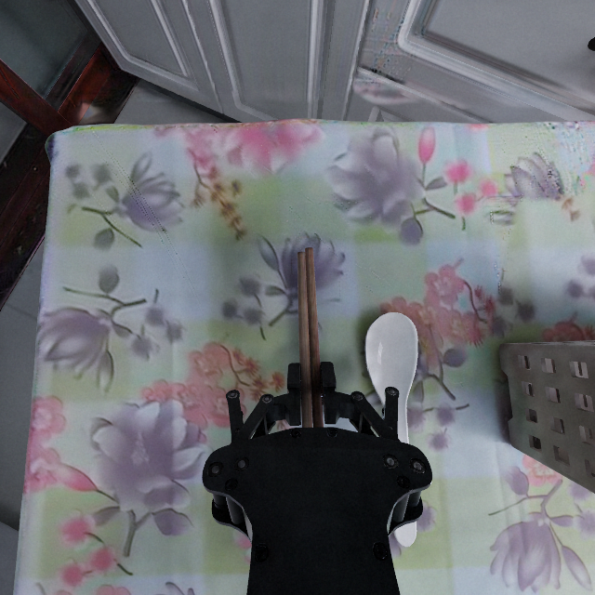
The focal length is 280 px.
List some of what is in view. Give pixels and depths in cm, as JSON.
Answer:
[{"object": "brown chopstick", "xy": [302, 309], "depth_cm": 16.9}]

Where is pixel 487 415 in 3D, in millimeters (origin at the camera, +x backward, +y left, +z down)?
(-208, -143, 88)

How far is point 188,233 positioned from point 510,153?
27.7 cm

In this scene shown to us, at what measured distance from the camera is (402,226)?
22.5cm

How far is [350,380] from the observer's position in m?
0.210

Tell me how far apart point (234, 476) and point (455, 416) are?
6.91 inches

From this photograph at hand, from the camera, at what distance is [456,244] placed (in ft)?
0.733

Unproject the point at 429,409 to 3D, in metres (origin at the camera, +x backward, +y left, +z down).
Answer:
(-0.208, -0.100, 0.084)

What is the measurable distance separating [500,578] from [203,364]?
0.260m

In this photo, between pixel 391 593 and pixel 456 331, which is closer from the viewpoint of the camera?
pixel 391 593

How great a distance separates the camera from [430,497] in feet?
0.657

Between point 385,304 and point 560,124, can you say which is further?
point 560,124

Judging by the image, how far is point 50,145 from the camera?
0.229 meters

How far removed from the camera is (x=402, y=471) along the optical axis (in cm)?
10.7

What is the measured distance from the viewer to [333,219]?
0.224 metres

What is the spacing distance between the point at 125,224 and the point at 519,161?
330mm

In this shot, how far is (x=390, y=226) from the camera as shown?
0.224 m

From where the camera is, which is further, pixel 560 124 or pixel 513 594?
pixel 560 124
